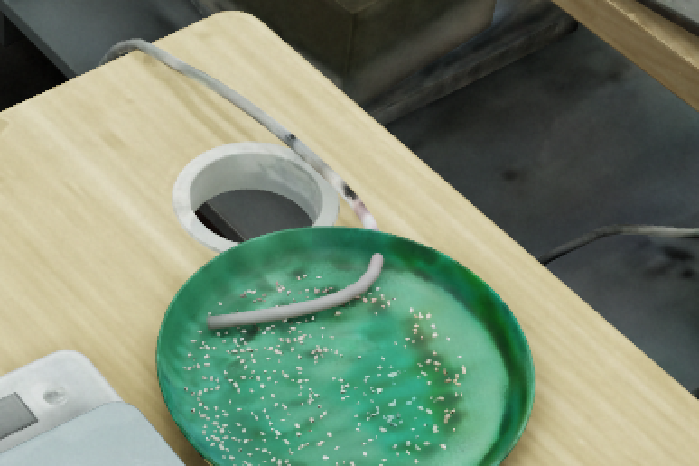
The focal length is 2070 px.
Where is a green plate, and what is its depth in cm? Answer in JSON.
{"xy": [380, 412], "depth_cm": 104.3}
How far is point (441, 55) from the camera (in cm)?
219.2
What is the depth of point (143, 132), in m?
1.176
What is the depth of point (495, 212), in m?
2.089
